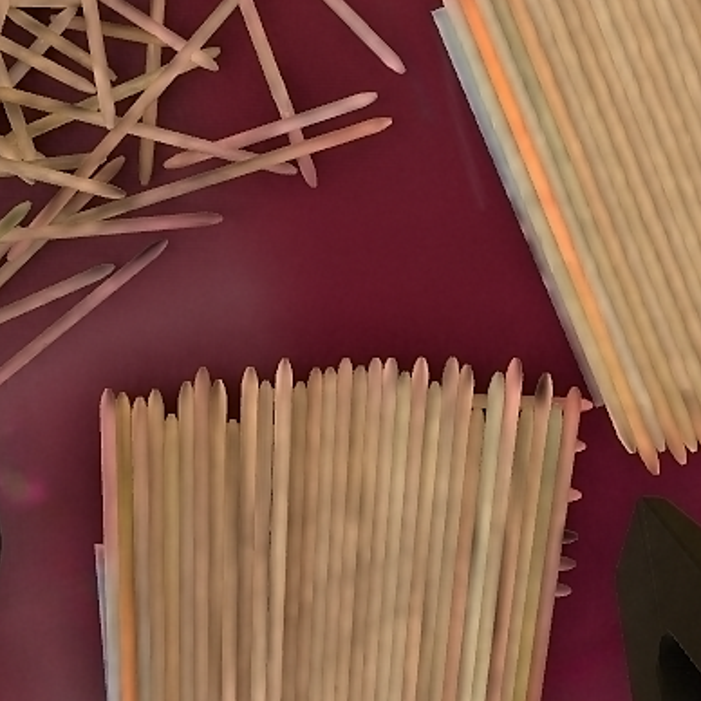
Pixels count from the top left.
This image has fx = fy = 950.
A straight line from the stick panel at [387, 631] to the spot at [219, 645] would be 2.2 cm long.
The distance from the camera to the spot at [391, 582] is 12.6 cm.
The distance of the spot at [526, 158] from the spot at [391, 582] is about 5.7 cm.
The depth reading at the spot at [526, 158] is 11.9 cm.
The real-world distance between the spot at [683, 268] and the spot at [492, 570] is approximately 4.6 cm.
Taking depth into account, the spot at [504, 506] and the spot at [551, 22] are 6.2 cm apart.
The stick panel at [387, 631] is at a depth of 12.7 cm.
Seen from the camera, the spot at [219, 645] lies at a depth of 12.7 cm.
